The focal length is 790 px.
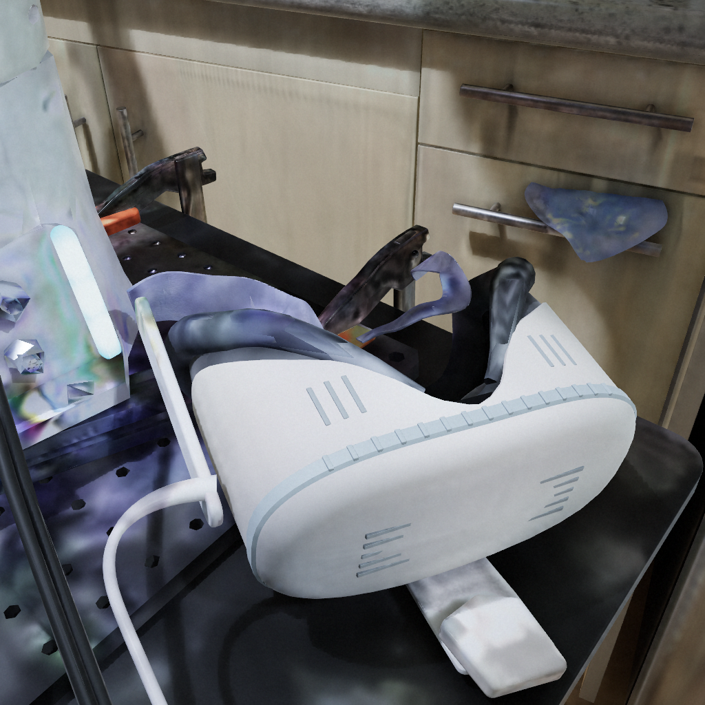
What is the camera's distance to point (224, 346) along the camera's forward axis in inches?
11.87

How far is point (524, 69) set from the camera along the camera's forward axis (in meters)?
0.721

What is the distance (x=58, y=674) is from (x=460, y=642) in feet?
0.497

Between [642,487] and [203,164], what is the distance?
719mm

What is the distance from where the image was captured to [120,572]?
33.2 cm

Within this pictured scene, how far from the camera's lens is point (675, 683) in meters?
0.831

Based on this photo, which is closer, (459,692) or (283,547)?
(283,547)

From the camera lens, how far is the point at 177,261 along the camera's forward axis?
525mm

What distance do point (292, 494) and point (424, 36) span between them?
23.78 inches

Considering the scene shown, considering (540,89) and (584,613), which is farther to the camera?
(540,89)

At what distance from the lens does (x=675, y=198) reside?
72.7cm

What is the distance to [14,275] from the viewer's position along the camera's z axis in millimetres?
329

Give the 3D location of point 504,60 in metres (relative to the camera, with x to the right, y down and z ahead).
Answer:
(0.140, -0.268, 0.724)

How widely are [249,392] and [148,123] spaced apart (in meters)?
0.765

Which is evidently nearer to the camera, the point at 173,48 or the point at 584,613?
the point at 584,613

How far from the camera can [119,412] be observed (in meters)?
0.372

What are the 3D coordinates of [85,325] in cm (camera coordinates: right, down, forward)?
(-12.4, -1.2, 36.6)
